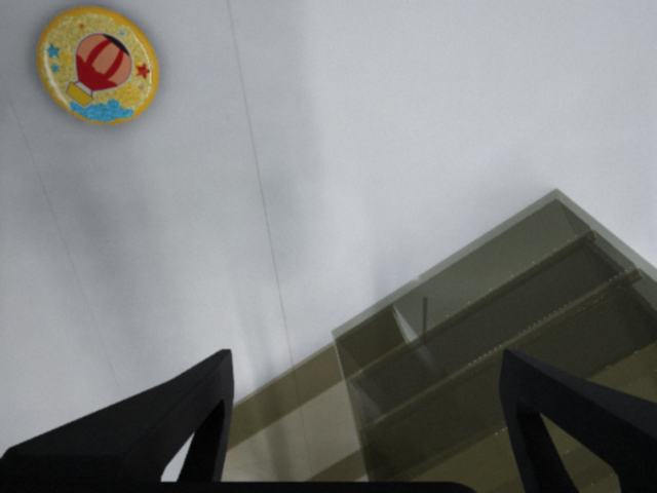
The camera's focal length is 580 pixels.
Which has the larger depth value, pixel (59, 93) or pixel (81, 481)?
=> The more distant is pixel (59, 93).
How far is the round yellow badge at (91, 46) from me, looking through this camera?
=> That's 0.213m.
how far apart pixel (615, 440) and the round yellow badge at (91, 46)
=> That's roughly 0.207m.
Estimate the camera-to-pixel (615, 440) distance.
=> It's roughly 0.101m from the lens.
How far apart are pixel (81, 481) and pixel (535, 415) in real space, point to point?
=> Around 0.110m, point to point.
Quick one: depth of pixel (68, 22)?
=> Roughly 0.209m from the viewpoint.
